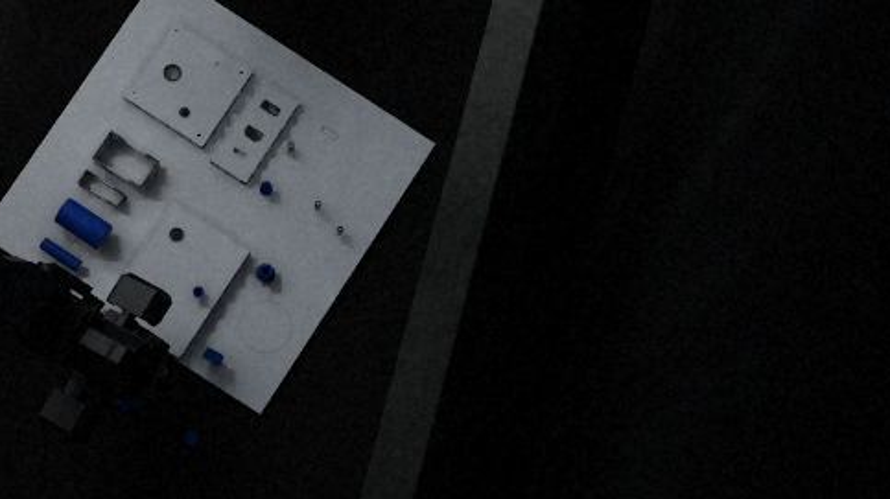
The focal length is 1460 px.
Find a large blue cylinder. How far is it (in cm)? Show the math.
Position in the image: (87, 231)
Edge pixels: (59, 208), (106, 239)
Span in the image = sqrt((106 - 59)^2 + (239 - 208)^2) = 56 px
True span: about 6.2 cm
Distance from the camera = focal length * true span / span in the image = 1460 * 6.2 / 56 = 161.6 cm
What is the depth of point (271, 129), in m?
1.702
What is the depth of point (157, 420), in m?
1.673
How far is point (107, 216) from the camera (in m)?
1.684
